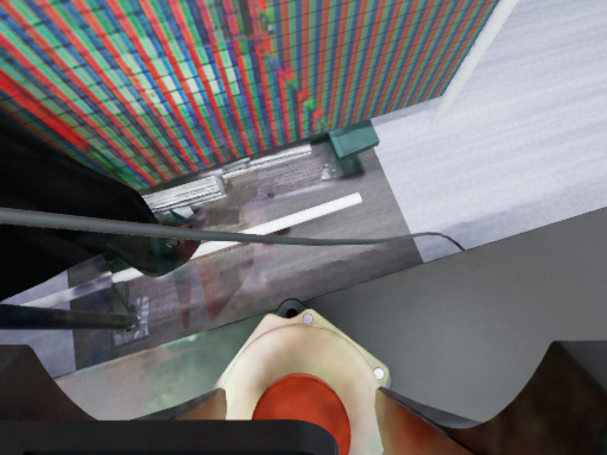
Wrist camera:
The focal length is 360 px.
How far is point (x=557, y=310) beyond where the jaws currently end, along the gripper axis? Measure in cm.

9.0cm.

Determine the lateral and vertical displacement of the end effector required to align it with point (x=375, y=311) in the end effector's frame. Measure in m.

0.050m right, 0.032m down.

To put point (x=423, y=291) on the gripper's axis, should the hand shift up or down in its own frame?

Down.

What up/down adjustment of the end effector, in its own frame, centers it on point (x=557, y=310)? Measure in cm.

3.0cm down.

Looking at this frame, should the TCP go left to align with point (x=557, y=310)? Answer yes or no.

No.

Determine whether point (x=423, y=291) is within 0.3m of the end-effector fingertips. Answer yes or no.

Yes.

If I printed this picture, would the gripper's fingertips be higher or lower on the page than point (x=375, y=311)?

Lower.

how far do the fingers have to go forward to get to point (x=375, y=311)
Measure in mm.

90mm.

